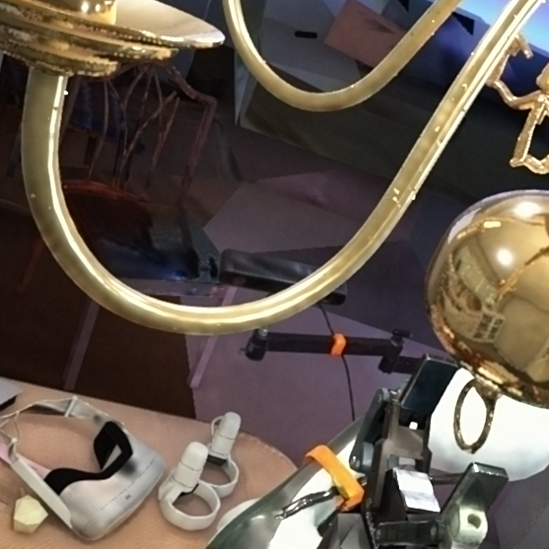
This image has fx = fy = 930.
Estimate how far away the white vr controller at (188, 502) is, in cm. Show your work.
Actual size ≈ 11.3 cm
Edge pixels: (179, 461), (195, 529)
Size in pixels = √((195 - 179)² + (529 - 461)²) = 70 px
Distance = focal length · actual size / size in pixels = 930 · 11.3 / 70 = 150.1 cm
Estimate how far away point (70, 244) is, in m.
0.276
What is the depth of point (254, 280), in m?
1.206
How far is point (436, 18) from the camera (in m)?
0.458
